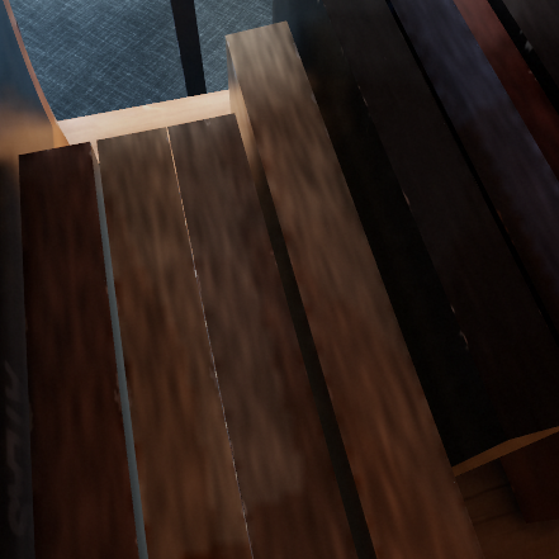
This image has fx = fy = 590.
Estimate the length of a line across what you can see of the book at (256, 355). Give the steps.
True size ~ 2.4 cm
Opposite edges: (215, 366), (299, 344)
Apparent size = sqrt((299 - 215)**2 + (366 - 344)**2) = 87 px
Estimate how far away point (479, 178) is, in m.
0.174
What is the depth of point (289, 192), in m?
0.191
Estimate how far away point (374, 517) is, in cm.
14.5
